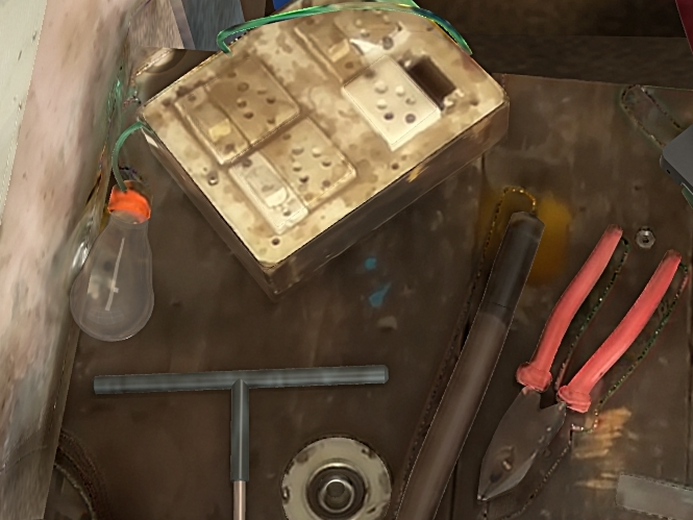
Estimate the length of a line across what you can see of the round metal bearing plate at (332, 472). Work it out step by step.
Real size: about 6.3 cm
Opposite edges: (281, 490), (390, 490)
Apparent size = 390 - 281 = 109 px
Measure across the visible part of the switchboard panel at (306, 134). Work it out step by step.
Real size: about 18.6 cm
Opposite edges: (199, 210), (448, 35)
Apparent size = sqrt((448 - 199)^2 + (210 - 35)^2) = 304 px
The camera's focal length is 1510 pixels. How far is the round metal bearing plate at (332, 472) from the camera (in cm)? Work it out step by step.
Depth = focal length * real size / apparent size = 1510 * 6.3 / 109 = 87.3 cm
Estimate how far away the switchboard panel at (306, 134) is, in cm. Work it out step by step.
Depth = focal length * real size / apparent size = 1510 * 18.6 / 304 = 92.4 cm
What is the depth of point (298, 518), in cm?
86.9
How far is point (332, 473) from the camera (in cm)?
87.2
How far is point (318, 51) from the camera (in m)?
0.930
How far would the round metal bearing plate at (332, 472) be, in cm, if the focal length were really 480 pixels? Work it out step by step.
Depth = focal length * real size / apparent size = 480 * 6.3 / 109 = 27.7 cm
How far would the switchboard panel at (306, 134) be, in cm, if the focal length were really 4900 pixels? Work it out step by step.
Depth = focal length * real size / apparent size = 4900 * 18.6 / 304 = 299.8 cm
